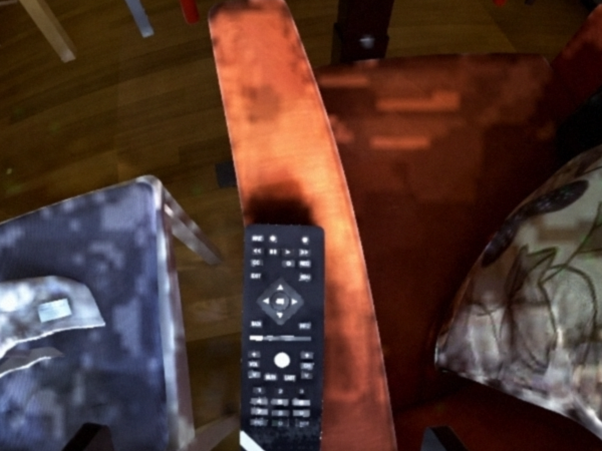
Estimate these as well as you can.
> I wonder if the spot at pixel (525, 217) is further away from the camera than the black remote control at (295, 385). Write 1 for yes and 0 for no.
1
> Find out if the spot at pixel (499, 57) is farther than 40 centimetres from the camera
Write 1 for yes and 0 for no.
1
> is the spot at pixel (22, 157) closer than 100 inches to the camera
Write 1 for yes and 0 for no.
1
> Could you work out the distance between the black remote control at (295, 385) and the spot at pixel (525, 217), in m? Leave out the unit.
0.273
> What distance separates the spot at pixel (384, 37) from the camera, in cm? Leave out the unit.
54.8
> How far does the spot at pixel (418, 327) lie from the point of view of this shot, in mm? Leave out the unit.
443
